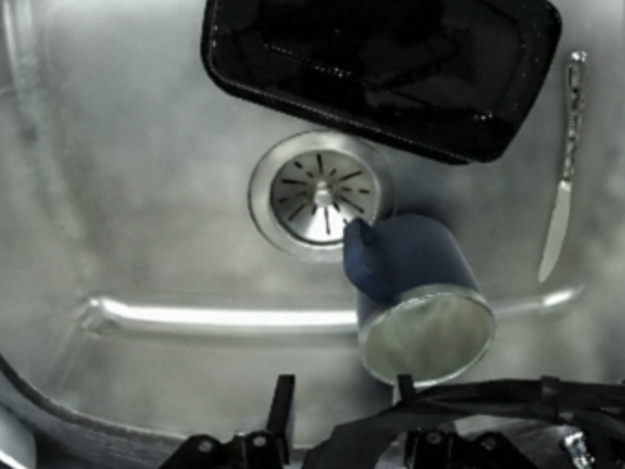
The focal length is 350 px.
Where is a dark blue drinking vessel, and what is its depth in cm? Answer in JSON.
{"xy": [423, 312], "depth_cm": 28.5}
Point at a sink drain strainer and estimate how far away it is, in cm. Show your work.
Pixel: (308, 201)
Opposite edges: (270, 196), (374, 196)
Apparent size = 374 - 270 = 104 px
Real size ≈ 8.3 cm
Distance = focal length × real size / apparent size = 350 × 8.3 / 104 = 27.9 cm
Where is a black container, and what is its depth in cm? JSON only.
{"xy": [440, 60], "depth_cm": 16.4}
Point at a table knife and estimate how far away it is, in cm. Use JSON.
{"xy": [577, 71], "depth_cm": 19.9}
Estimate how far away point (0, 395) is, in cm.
19.5
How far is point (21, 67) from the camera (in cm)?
18.0
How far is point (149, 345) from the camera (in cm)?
28.9
